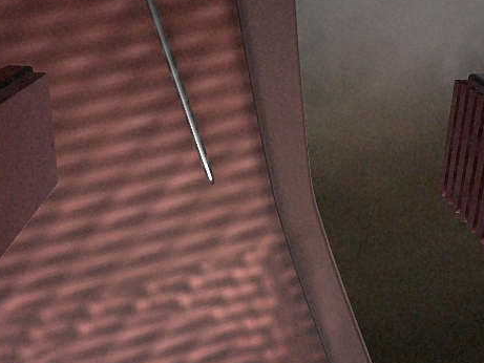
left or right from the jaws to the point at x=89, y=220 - left
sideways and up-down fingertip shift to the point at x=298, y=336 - right 0.02 m / down 0.07 m
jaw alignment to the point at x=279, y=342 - right 0.01 m / down 0.08 m
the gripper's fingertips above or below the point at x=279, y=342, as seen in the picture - above
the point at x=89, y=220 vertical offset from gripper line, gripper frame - down 0.03 m
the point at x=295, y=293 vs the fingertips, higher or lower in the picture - lower
